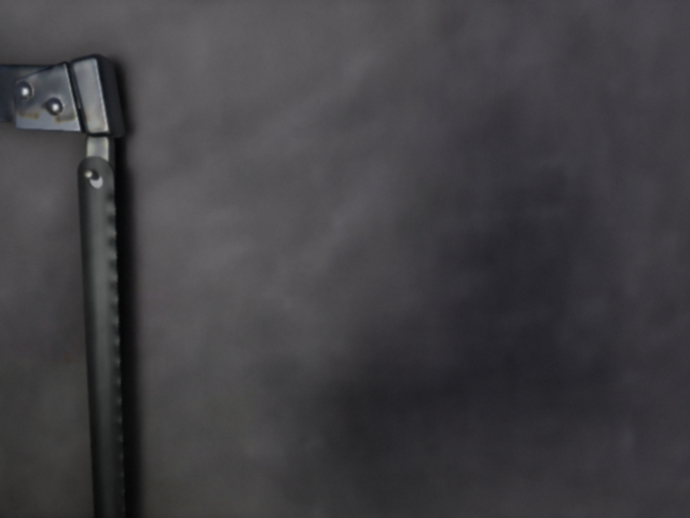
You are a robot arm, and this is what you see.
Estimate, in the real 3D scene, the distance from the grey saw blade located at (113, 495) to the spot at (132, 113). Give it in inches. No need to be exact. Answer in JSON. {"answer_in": 5}
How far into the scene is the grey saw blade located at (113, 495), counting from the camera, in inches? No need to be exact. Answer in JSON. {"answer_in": 6}
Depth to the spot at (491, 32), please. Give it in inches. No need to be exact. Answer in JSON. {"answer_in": 5}
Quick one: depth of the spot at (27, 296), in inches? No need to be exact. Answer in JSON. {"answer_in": 6}
